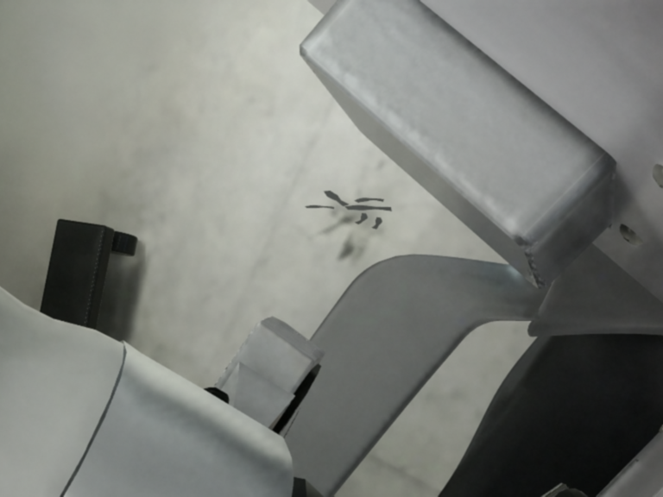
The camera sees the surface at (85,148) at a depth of 1.33 m.
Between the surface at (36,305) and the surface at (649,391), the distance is 0.86 m.
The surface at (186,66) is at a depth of 1.31 m.
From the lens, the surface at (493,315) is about 0.52 m away.
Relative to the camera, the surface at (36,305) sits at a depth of 1.31 m.
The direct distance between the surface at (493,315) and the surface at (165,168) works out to 0.83 m.
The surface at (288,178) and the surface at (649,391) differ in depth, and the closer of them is the surface at (649,391).
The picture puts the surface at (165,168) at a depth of 1.29 m.
